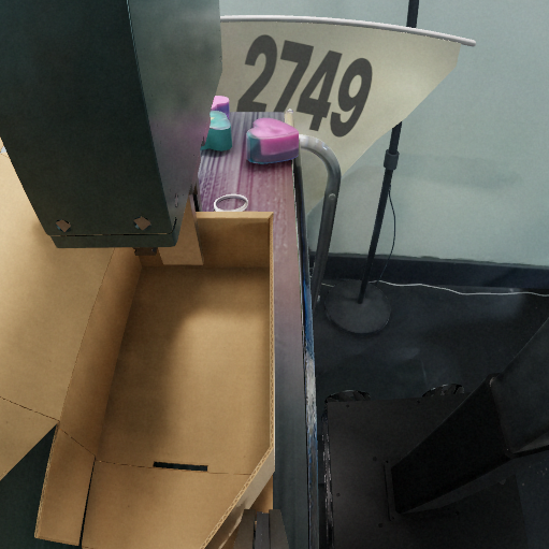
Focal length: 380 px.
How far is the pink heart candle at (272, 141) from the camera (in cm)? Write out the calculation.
Real size ≈ 4.5 cm
Edges: (246, 141), (298, 141)
Apparent size = 298 − 246 = 52 px
Depth = focal length × real size / apparent size = 380 × 4.5 / 52 = 32.9 cm
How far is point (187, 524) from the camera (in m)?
0.13
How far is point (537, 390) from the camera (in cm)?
38.0
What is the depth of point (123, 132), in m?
0.08
